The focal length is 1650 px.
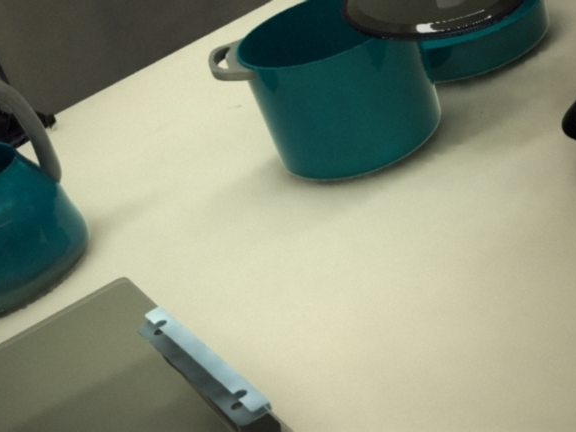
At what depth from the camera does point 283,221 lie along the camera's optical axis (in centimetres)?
98.1

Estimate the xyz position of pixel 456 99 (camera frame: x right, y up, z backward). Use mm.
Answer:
(108, 74, -1055)

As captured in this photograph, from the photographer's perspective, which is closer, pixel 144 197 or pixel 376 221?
pixel 376 221

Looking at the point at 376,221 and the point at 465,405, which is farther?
the point at 376,221

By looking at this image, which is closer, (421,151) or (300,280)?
(300,280)

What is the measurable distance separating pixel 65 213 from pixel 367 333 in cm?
26.6

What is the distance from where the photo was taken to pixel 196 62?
4.190 ft

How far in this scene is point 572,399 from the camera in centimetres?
72.9

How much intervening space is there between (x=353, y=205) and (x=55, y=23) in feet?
1.852

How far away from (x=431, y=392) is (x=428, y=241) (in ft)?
0.484

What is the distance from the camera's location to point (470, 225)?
2.955 ft

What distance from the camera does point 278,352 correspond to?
0.848 m

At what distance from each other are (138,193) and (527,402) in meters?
0.418

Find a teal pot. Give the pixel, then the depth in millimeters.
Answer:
(332, 91), 969 millimeters

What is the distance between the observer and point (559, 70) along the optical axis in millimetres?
1042

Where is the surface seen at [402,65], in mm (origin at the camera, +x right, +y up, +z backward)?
(68, 89, -981)

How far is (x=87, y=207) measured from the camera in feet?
3.595

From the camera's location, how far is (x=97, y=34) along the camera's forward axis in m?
1.478
